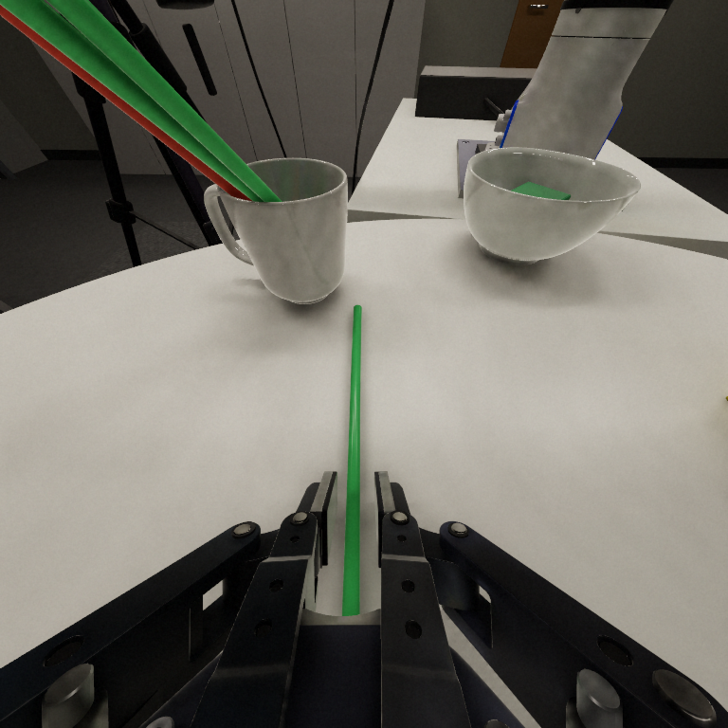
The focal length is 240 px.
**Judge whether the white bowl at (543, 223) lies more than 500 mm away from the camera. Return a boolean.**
False

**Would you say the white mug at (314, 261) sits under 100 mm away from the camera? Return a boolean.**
False

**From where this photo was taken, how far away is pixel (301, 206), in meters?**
Around 0.155 m.

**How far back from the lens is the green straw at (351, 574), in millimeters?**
Around 115 mm.

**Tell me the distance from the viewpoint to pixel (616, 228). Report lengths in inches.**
Around 13.6 in.

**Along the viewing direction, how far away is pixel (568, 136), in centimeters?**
Around 34.2 cm.

